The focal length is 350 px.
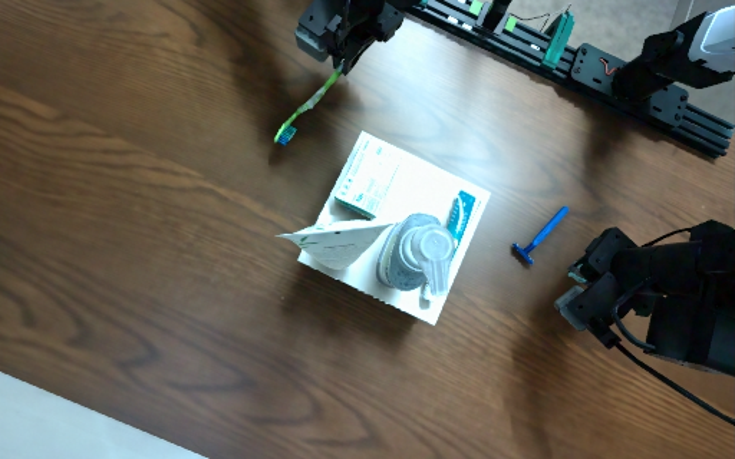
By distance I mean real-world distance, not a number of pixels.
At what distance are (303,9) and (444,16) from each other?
0.231 meters

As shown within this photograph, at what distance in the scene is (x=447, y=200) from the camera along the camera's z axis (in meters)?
0.451

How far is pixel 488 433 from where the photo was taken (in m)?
0.511

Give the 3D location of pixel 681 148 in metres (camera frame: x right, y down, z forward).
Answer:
(0.541, -0.140, 0.597)

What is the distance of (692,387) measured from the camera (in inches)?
21.58

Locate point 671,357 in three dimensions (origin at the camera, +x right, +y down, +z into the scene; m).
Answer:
(0.287, 0.121, 0.327)

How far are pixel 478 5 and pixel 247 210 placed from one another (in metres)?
0.501

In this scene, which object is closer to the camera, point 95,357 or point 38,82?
point 95,357

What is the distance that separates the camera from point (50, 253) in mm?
486

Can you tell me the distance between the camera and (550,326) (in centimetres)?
53.9

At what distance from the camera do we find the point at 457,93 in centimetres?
57.1

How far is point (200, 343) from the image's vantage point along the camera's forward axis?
19.27 inches

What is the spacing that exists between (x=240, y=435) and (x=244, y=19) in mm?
626

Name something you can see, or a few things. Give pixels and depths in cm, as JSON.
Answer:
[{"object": "teal toothpaste tube", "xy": [468, 208], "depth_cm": 43.9}, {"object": "blue razor", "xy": [554, 220], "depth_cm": 54.4}, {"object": "white tube", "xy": [316, 241], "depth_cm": 24.4}]

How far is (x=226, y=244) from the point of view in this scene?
1.669 feet

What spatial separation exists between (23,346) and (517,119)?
799mm

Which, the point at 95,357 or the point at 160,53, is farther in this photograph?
the point at 160,53

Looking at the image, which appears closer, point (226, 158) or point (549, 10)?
point (226, 158)
